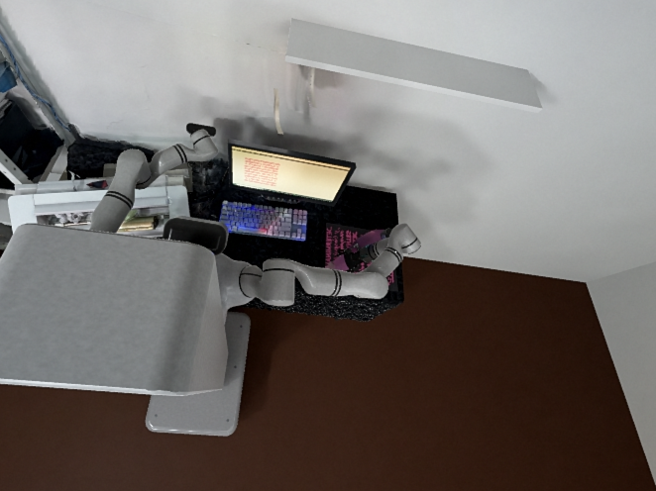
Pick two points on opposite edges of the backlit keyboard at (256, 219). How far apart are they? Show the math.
Physical size ~ 35.5 cm
Edges: (220, 215), (306, 225)
Size in pixels = sqrt((306 - 220)**2 + (225 - 215)**2) = 87 px
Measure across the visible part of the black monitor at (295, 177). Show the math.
Physical size ~ 43.8 cm
Edges: (228, 165), (344, 187)
Size in pixels = sqrt((344 - 228)**2 + (187 - 165)**2) = 118 px
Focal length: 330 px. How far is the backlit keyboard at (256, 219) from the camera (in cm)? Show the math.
Distance from the camera = focal length * physical size / size in pixels = 330 * 35.5 / 87 = 134.7 cm
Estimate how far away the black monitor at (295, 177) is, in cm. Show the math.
Distance from the camera = focal length * physical size / size in pixels = 330 * 43.8 / 118 = 122.5 cm
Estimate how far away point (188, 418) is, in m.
1.45
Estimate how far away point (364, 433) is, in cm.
178.8
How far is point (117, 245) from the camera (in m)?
0.36
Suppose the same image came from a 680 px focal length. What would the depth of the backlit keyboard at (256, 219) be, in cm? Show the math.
Distance from the camera = focal length * physical size / size in pixels = 680 * 35.5 / 87 = 277.5 cm
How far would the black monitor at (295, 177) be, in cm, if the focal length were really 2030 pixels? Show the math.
Distance from the camera = focal length * physical size / size in pixels = 2030 * 43.8 / 118 = 753.5 cm
